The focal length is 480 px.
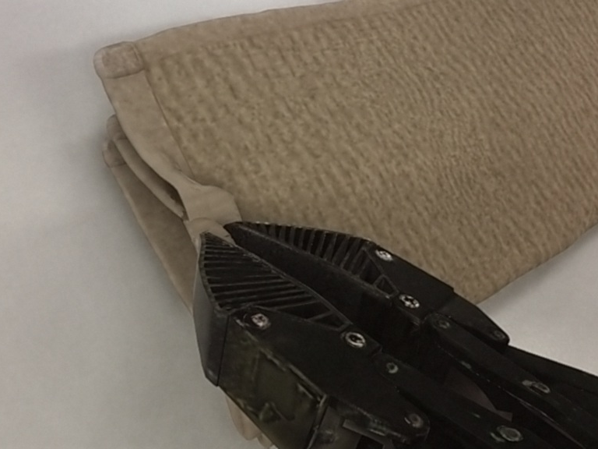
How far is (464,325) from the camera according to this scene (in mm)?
136

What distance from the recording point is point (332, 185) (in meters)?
0.212

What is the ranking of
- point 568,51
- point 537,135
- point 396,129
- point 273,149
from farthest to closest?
1. point 568,51
2. point 537,135
3. point 396,129
4. point 273,149

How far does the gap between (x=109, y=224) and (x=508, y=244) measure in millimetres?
199

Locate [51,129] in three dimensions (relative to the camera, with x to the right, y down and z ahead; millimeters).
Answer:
(-108, -41, 203)

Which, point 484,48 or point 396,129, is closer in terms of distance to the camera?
point 396,129

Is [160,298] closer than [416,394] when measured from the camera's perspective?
No

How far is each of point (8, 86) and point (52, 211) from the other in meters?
0.058

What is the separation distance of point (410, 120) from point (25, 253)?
0.619 feet

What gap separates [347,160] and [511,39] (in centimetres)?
15.8

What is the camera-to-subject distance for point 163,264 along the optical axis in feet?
0.657

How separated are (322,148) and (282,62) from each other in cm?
4.5

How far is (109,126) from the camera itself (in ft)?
0.644

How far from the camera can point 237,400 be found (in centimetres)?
12.6

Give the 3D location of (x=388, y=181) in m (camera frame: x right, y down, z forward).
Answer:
(0.042, -0.020, 0.228)

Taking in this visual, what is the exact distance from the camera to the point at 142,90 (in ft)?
0.611

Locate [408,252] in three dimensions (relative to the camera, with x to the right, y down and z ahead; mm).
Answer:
(50, 13, 223)

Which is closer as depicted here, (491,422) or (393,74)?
(491,422)

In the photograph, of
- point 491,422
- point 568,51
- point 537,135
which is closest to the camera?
point 491,422

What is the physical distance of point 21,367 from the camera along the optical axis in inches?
7.14

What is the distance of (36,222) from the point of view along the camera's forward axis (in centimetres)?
19.4

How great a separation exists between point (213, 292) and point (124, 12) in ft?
0.542

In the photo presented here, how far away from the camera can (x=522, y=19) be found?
1.021ft
